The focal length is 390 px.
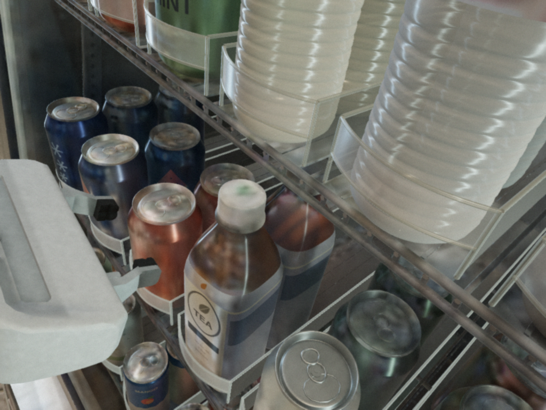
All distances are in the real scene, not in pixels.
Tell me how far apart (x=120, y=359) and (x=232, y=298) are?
40.1cm

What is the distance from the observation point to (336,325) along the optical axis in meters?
0.291

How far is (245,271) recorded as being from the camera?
253mm

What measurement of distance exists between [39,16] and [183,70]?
269 millimetres

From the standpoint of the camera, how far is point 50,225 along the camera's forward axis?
0.288m

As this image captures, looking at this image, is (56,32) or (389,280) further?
(56,32)

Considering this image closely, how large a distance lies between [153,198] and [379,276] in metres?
0.209

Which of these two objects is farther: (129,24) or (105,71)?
(105,71)

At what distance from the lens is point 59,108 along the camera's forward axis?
0.446 metres

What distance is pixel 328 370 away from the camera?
253 millimetres

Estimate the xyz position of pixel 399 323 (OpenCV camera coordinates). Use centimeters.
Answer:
(9.2, 8.6, 28.7)

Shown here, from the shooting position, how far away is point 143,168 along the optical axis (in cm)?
40.5

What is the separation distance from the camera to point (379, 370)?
26.8cm

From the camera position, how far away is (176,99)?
495 millimetres

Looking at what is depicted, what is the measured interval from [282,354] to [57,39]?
16.79 inches

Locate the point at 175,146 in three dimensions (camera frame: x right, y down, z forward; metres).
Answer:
(-0.104, -0.063, 0.420)

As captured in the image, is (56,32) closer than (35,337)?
No

